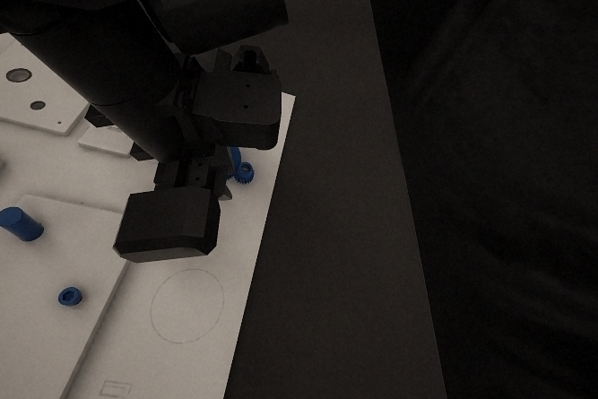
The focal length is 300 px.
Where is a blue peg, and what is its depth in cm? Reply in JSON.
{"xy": [20, 224], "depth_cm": 23.5}
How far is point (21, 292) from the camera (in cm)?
23.7
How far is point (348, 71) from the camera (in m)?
0.536
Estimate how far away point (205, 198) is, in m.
0.202
